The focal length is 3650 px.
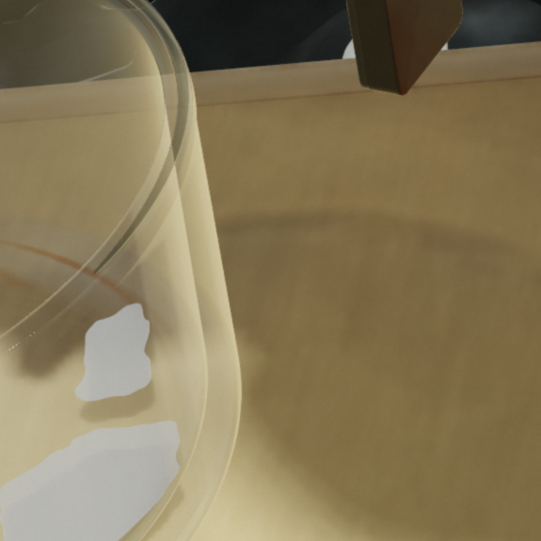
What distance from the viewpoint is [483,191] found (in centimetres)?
67.4

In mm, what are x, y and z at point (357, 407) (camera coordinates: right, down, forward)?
(15, 24, 632)

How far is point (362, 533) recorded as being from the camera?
0.604 metres

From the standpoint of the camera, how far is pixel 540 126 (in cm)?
68.7

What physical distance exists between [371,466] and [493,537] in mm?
31

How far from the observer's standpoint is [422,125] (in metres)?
0.696

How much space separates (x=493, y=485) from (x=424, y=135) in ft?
0.351

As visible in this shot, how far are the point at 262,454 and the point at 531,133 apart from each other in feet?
0.315

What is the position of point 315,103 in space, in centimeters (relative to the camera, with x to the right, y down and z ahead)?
(0.9, -3.2, 71.1)

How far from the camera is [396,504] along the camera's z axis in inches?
23.94

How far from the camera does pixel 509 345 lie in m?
0.635

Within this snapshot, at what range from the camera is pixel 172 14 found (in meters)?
1.071

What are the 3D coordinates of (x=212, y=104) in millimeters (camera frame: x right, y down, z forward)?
(-11, -33, 720)

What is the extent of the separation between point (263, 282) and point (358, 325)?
0.025 metres

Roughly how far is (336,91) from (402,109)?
0.66 inches

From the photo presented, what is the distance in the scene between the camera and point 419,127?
0.696m

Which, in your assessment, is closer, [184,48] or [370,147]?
[370,147]

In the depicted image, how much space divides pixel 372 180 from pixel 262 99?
0.041 m

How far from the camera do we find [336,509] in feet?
2.004
